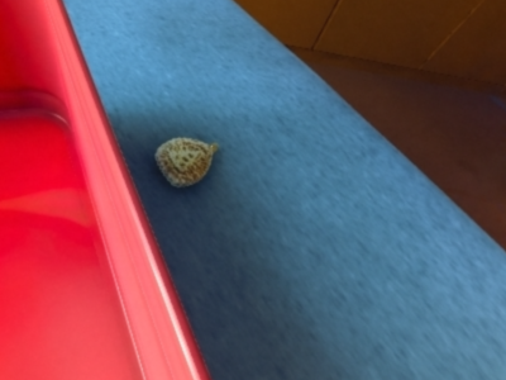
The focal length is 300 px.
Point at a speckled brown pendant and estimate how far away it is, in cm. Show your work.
Position in the image: (196, 156)
Edge pixels: (155, 156), (208, 167)
Apparent size = √((208 - 155)² + (167 - 156)²) = 54 px
Physical size ≈ 2.2 cm
Distance = focal length · physical size / apparent size = 300 · 2.2 / 54 = 12.2 cm
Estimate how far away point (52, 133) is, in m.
0.121
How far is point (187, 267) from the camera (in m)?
0.110
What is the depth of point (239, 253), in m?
0.118
